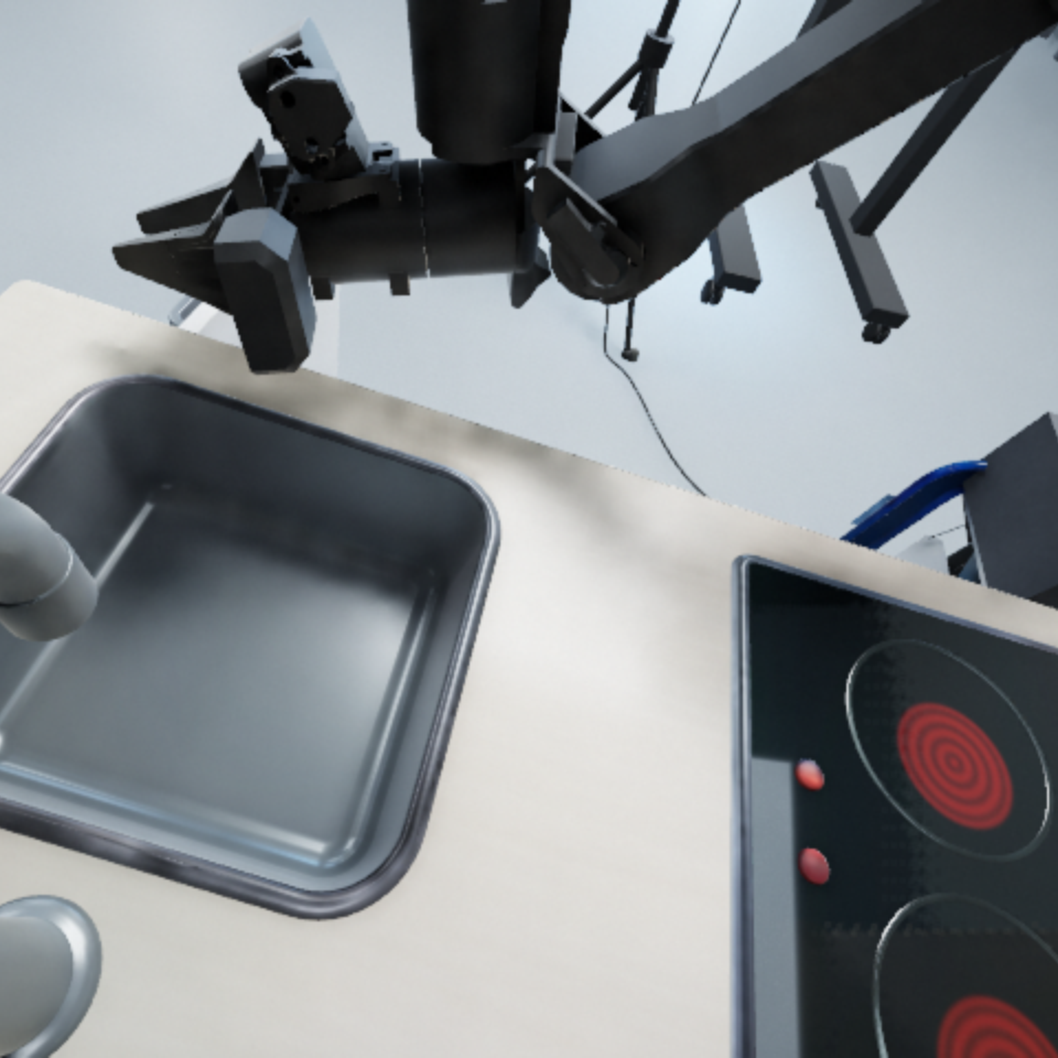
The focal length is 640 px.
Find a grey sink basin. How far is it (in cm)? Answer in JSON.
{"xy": [289, 622], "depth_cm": 36.3}
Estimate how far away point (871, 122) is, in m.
0.260
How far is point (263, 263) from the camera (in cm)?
25.6
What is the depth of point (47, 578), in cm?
12.7
